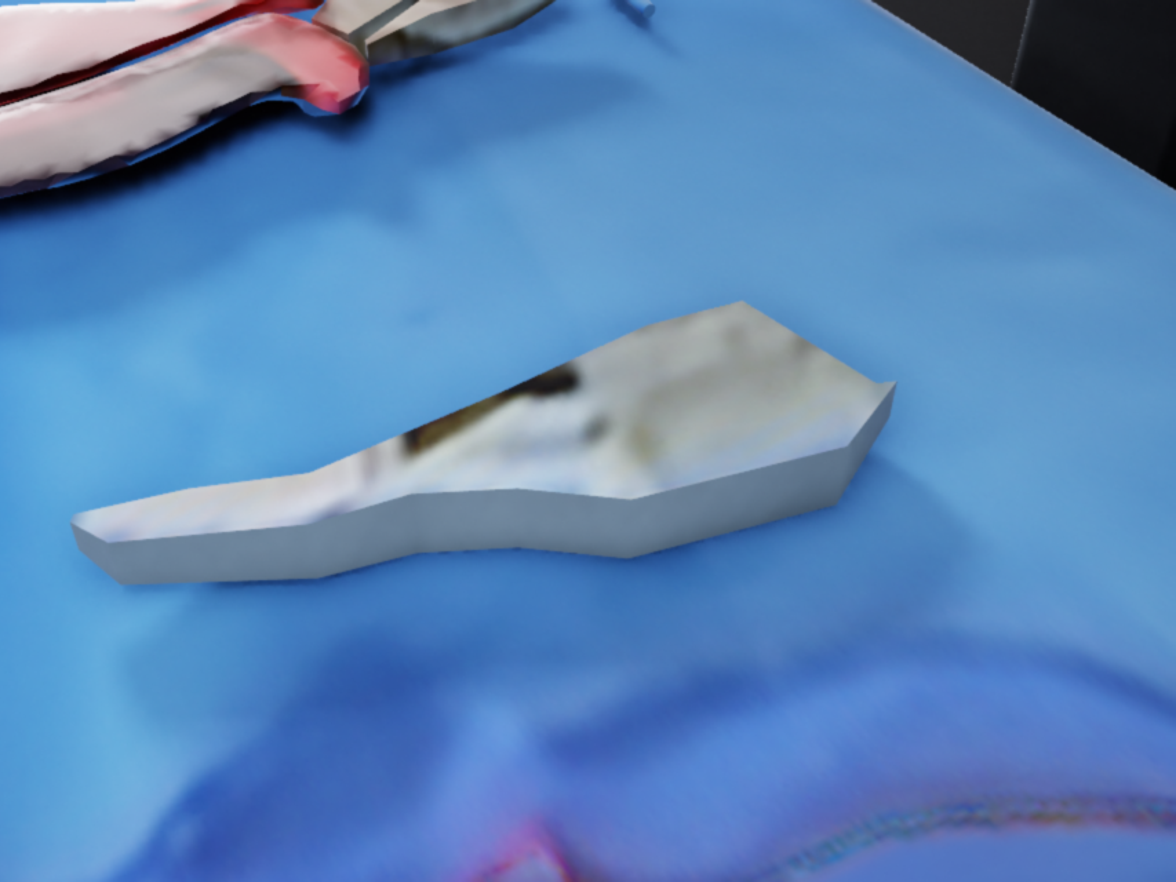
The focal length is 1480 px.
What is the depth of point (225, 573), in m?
0.198
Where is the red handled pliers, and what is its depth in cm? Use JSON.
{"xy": [58, 37], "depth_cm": 28.5}
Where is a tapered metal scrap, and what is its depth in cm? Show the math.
Position in the image: (709, 405)
Edges: (111, 577), (872, 381)
Apparent span = √((872 - 111)² + (577 - 381)²) = 786 px
Actual span ≈ 10.9 cm
Depth = focal length × actual span / apparent span = 1480 × 10.9 / 786 = 20.5 cm
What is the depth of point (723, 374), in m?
0.213
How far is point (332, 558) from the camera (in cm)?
19.9
